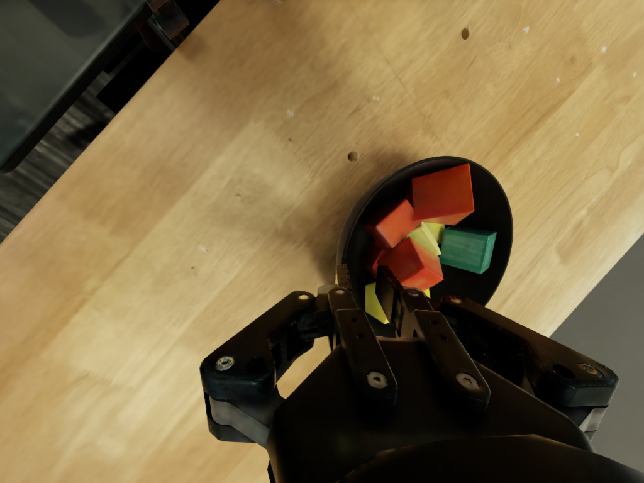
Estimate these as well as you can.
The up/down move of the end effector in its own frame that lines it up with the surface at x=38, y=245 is 1.7 centimeters up.
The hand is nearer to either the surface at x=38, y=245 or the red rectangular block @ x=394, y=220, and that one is the red rectangular block @ x=394, y=220.
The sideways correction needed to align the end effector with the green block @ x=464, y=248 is 11.1 centimeters to the right.
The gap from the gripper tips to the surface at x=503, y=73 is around 27.5 centimeters.
